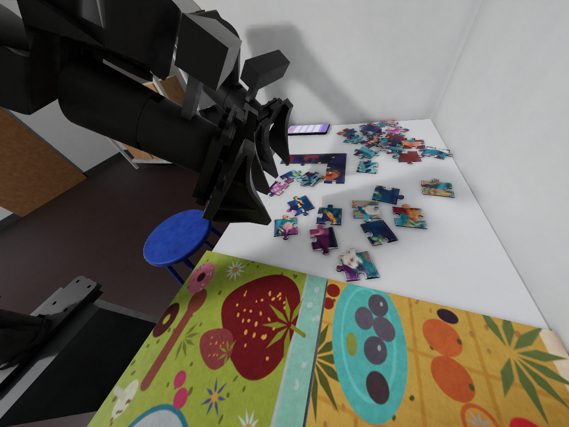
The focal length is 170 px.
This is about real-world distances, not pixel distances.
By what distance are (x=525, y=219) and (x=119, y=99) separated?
45.6cm

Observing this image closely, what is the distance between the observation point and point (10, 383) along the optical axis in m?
0.24

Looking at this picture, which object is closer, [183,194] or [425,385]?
[425,385]

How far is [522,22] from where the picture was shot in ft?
0.82

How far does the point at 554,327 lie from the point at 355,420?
22.8 centimetres

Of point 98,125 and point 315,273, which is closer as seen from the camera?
point 98,125

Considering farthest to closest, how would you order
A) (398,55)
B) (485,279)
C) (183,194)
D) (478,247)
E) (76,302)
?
(183,194)
(398,55)
(76,302)
(478,247)
(485,279)

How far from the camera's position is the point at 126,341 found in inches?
13.33

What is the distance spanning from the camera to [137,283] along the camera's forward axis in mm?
1207

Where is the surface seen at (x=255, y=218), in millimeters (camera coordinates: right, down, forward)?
(-38, 7, 226)

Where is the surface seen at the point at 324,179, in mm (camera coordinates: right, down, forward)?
(97, -81, 410)

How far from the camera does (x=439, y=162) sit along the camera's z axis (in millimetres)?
382

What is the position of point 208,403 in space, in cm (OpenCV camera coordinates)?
(-8.4, 20.9, 18.6)

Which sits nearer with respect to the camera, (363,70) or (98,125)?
(98,125)

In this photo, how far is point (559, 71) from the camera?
19.7 centimetres

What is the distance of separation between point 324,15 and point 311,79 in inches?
5.24

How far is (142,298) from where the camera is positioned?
1.12 m

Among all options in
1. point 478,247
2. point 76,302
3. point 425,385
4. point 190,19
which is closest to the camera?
point 190,19

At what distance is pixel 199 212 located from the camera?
881 millimetres

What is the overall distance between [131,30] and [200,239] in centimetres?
73.0

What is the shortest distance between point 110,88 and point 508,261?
47.4cm

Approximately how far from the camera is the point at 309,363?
193 millimetres

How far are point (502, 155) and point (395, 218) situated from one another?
17.3 cm
